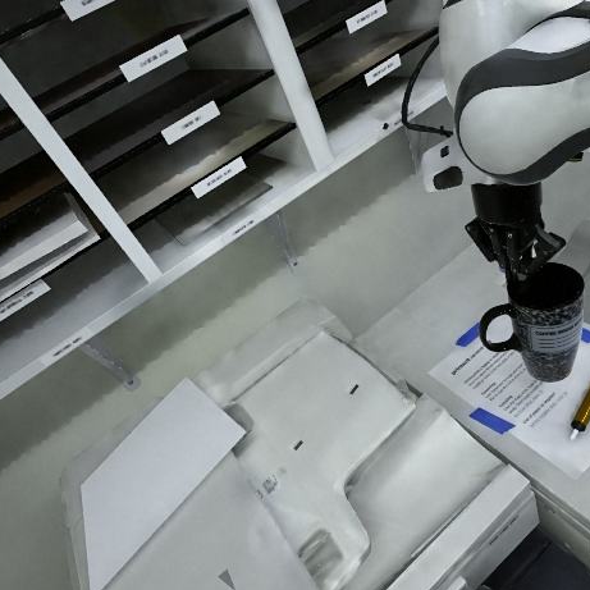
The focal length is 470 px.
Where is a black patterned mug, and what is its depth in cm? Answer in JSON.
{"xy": [549, 297], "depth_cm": 64.2}
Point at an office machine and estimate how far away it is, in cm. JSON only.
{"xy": [330, 439], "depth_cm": 64.0}
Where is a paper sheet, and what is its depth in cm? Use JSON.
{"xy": [115, 488], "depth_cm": 67.5}
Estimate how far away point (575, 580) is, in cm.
67.1
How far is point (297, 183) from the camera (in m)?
0.608
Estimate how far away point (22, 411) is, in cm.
83.6
